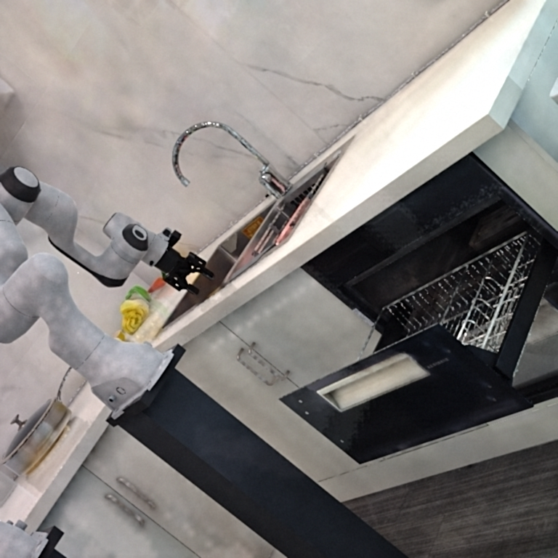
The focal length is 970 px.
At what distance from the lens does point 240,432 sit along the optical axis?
2316 millimetres

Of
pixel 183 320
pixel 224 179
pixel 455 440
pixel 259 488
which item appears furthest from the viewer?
pixel 224 179

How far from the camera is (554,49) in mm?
1880

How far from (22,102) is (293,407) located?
1.705 metres

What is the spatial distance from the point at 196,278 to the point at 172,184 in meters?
0.366

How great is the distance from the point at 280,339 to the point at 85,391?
101.7 cm

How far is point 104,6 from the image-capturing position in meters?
2.770

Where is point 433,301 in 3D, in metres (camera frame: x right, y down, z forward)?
(0.387, 0.056, 2.431)

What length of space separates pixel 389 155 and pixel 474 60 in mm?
268

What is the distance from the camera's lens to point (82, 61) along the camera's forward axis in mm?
2976

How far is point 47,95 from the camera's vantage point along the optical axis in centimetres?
316.8

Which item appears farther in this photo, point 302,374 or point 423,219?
point 302,374

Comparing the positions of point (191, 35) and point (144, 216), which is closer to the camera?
point (191, 35)

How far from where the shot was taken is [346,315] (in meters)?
2.373

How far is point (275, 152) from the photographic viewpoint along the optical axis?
289.2 centimetres

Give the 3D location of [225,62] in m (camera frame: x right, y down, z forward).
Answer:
(-0.150, -0.606, 2.721)

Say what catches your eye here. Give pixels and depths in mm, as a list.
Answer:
- metal pan (22, 458): 2999 mm
- lidded pan (19, 440): 3011 mm
- chrome faucet (186, 135): 2792 mm

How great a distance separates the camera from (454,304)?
90.82 inches
